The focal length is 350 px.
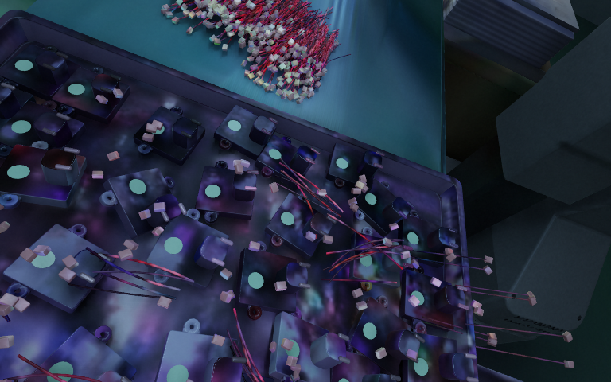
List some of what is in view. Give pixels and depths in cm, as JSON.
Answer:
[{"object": "module", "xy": [256, 298], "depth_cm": 20.2}]

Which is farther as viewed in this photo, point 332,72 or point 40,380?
point 332,72

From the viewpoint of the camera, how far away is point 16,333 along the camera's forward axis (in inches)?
6.90

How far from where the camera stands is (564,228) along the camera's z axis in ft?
2.533

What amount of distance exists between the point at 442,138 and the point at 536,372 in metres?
1.137

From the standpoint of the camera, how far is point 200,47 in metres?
0.318

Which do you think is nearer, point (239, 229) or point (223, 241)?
point (223, 241)

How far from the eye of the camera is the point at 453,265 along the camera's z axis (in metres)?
0.270

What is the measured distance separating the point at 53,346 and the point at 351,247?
0.185 meters

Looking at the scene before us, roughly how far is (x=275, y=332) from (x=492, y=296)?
29.98 inches

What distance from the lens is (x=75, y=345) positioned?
168 millimetres

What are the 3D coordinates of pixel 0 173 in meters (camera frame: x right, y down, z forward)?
(-0.167, -0.010, 0.190)

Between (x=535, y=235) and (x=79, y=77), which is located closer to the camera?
(x=79, y=77)

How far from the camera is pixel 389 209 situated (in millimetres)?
264

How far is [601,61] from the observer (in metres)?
0.525

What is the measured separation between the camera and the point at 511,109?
2.249ft

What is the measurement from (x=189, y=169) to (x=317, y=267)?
0.376 ft

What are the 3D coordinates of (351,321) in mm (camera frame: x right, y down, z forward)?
(31, 88, 232)
